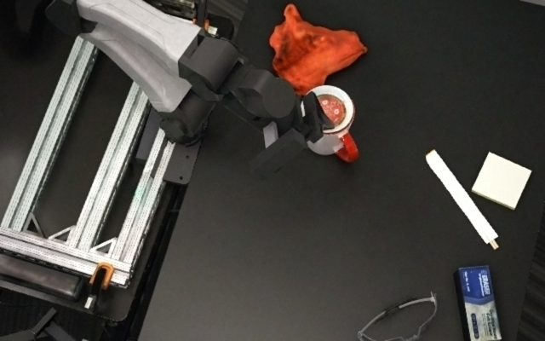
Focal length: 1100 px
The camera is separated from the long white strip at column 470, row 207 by 1.9 metres.
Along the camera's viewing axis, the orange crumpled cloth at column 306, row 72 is 2.0 metres out.
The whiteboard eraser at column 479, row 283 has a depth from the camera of 1.8 metres.
